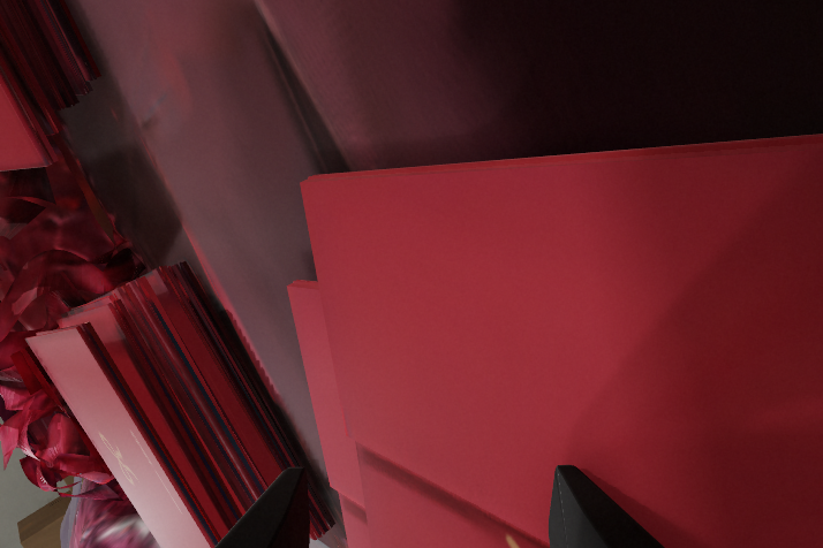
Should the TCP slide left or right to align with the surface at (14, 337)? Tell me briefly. Left!
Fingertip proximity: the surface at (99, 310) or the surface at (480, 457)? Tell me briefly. The surface at (480, 457).
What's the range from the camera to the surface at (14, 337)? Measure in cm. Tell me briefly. 43.6 cm, roughly.
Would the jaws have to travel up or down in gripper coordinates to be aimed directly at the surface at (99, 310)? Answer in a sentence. The gripper should go down.
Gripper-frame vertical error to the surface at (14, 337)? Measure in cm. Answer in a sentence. You'd move 14.8 cm down.
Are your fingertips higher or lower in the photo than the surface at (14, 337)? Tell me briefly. In the photo, the fingertips appear lower than the surface at (14, 337).
